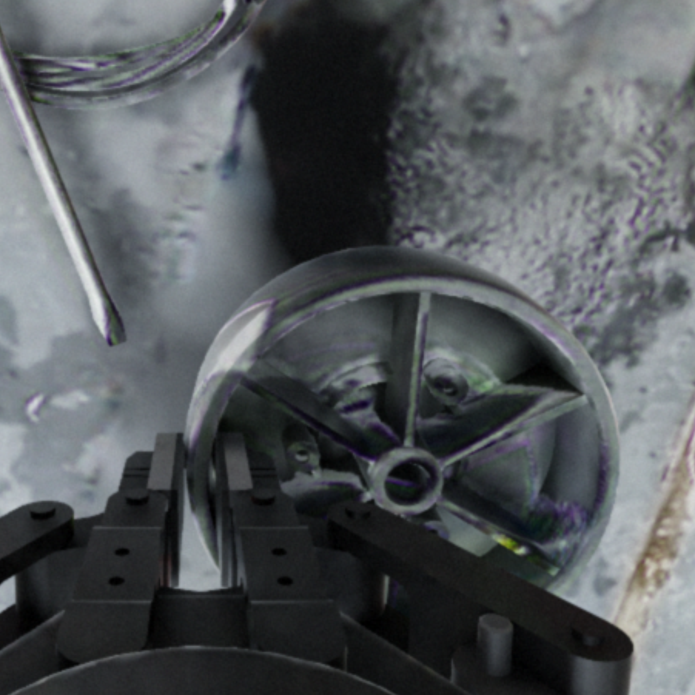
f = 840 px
Question: Which is at less depth: point (386, 558) or point (176, 680)?
Answer: point (176, 680)

Question: Of point (62, 219) and point (398, 570), which sits deeper in the scene?
Answer: point (62, 219)

Question: By what amount is point (159, 461) deeper than point (621, 674)? Report lengths in cm.
Answer: 6 cm

Question: I'm wondering how far point (386, 558) is from point (62, 219). Report lengths in cm.
Answer: 19 cm

Question: Camera-to-point (580, 692) range? Report lengths in cm.
Answer: 13 cm

Question: Find the real distance, not the image one, between point (621, 674) and point (176, 680). Report lengths in cm.
Answer: 8 cm

